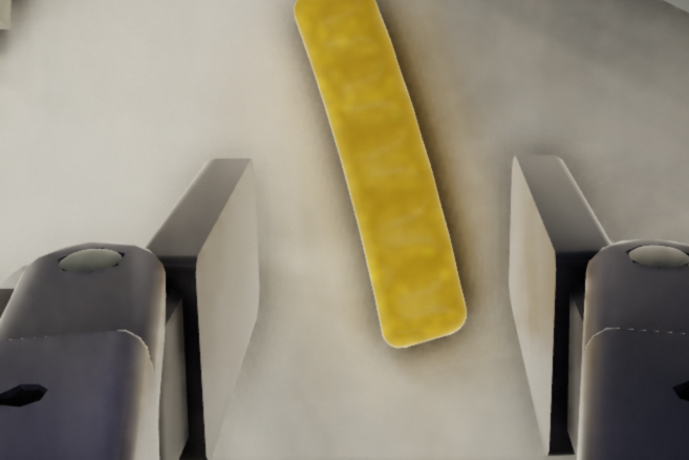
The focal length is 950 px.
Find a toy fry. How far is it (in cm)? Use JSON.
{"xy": [423, 301], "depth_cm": 12.9}
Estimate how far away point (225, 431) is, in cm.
13.7
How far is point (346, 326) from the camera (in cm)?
13.9
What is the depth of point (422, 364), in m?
0.138
